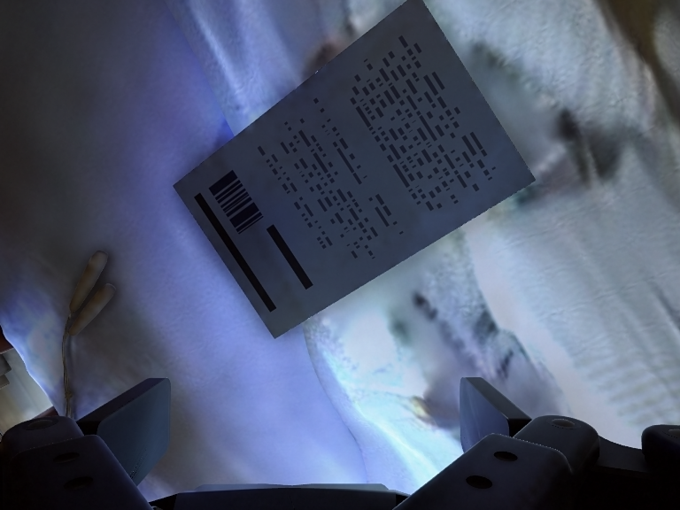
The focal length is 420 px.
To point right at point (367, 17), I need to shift 1.0 inches right and 7.6 inches up.
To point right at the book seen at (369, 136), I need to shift 1.0 inches right and 4.8 inches up.
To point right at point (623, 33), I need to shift 6.6 inches right and 6.8 inches up.
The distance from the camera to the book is 10.1 inches.
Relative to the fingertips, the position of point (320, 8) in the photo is higher.
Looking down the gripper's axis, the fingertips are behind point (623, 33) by 3.7 inches.
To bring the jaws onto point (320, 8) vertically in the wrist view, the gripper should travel 7.8 inches up.
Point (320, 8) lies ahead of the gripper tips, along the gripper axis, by 4.6 inches.
